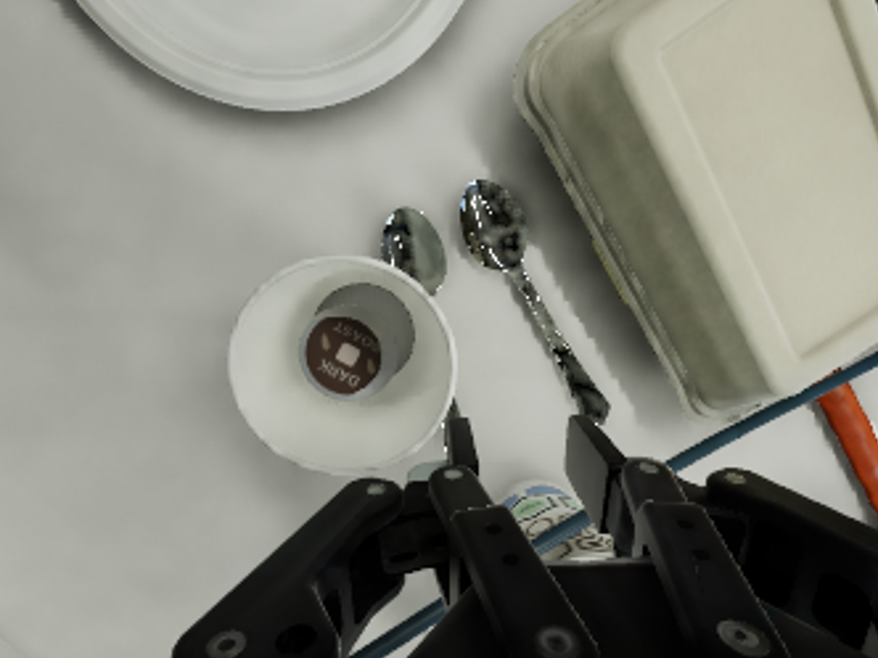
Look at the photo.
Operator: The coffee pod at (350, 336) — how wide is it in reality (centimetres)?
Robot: The coffee pod at (350, 336): about 4.9 centimetres.
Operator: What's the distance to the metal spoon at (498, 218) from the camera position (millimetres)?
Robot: Roughly 294 millimetres from the viewpoint.
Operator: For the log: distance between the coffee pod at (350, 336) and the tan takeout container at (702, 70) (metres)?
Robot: Best guess: 0.198 metres.
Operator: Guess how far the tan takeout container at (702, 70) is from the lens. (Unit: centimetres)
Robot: I'd say 21.9 centimetres.
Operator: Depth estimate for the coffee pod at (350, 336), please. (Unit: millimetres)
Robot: 258 millimetres or so.
